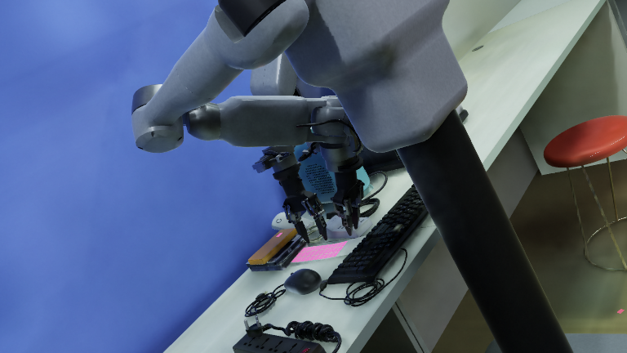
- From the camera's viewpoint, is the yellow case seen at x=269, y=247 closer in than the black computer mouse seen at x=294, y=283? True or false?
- False
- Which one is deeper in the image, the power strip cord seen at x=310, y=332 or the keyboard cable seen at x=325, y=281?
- The keyboard cable
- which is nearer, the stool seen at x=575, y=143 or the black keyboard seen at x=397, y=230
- The black keyboard
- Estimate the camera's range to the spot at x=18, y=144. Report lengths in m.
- Roughly 1.26 m
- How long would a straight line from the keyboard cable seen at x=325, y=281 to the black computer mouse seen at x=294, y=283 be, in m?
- Roughly 0.07 m
